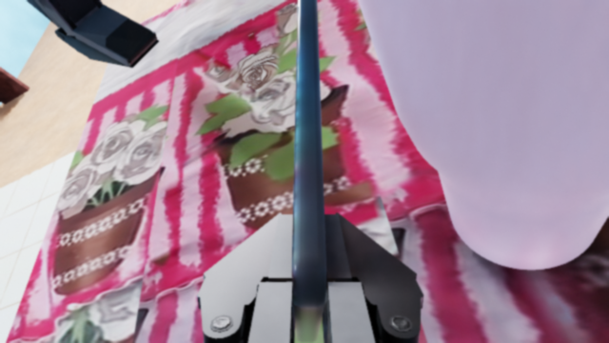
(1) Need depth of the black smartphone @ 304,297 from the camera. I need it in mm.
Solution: About 86 millimeters.
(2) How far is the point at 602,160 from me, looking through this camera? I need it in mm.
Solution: Estimated at 80 millimeters.
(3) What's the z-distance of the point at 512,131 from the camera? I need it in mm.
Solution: It's 78 millimeters away.
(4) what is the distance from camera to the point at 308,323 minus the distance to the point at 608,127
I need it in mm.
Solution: 36 millimeters behind.
